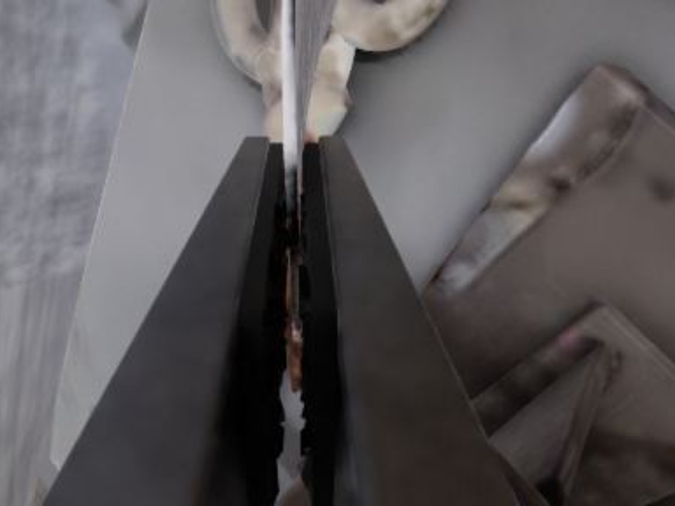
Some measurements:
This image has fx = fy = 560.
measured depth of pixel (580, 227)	15.5 centimeters
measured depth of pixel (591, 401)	12.9 centimeters
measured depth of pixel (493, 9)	16.0 centimeters
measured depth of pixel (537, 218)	16.0 centimeters
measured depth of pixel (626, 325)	14.8 centimeters
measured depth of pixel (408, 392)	3.4 centimeters
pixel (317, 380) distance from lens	4.4 centimeters
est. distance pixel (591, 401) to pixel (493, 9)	10.7 centimeters
